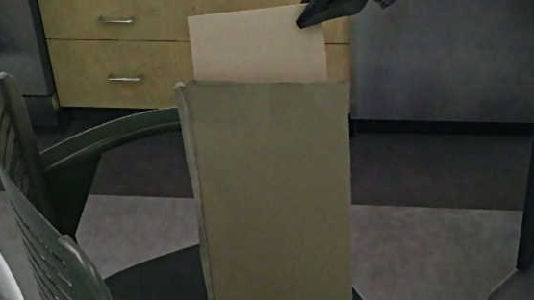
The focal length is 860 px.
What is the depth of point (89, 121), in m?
2.878
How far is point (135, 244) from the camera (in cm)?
232.2
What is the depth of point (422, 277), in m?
2.169
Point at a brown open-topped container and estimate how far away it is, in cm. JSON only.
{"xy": [245, 149], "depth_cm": 101.1}
